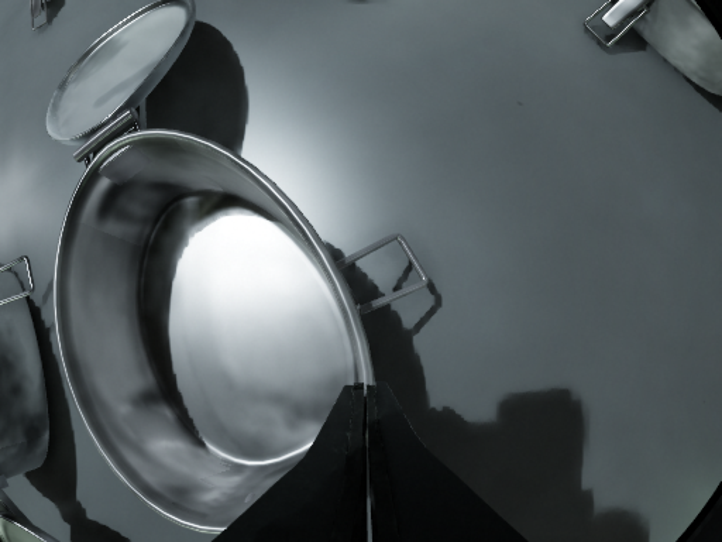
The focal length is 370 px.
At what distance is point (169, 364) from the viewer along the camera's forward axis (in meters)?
0.169

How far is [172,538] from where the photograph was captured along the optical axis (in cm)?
16.2

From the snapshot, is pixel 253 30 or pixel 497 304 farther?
pixel 253 30

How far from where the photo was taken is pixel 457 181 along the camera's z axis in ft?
0.600

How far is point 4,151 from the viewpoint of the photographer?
21.2cm

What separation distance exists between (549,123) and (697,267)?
133mm

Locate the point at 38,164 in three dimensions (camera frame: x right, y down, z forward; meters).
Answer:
(-0.247, -0.082, 0.204)

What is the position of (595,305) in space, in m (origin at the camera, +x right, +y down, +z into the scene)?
(0.124, 0.018, 0.170)

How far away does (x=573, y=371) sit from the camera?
16.6cm

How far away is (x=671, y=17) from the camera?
15.6cm

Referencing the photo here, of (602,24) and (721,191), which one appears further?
(602,24)

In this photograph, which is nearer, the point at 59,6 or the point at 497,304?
the point at 497,304

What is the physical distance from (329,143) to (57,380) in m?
0.228

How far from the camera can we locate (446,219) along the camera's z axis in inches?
7.09

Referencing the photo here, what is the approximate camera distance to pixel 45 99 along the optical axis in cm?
21.4

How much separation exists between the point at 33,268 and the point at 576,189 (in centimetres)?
35.1

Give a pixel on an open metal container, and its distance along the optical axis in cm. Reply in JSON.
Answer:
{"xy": [195, 263], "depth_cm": 17.6}

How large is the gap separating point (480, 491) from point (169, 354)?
6.76 inches
